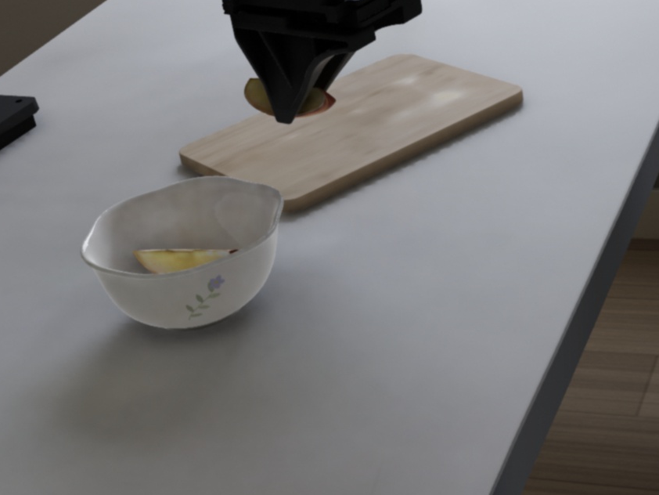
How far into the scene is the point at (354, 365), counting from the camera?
798 millimetres
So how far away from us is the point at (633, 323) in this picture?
2146 millimetres
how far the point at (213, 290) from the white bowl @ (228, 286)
9 millimetres
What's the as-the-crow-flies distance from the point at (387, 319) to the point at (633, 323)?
1378 millimetres
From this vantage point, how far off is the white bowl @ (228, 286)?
828 millimetres
